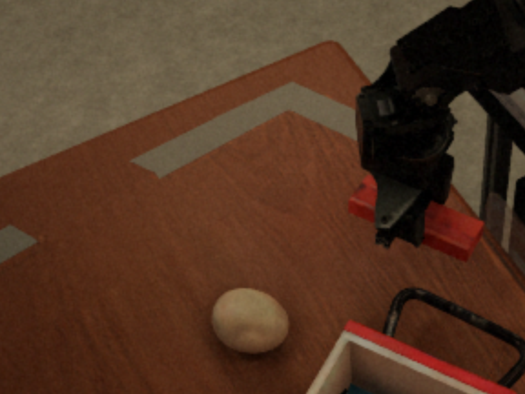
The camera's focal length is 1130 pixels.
(1) Would the beige egg located at x=243, y=332 go between two walls 0.88 in apart? Write 1 for yes and 0 for no.
Solution: 0
(2) Range to the beige egg located at x=243, y=332?
Solution: 30.4 in
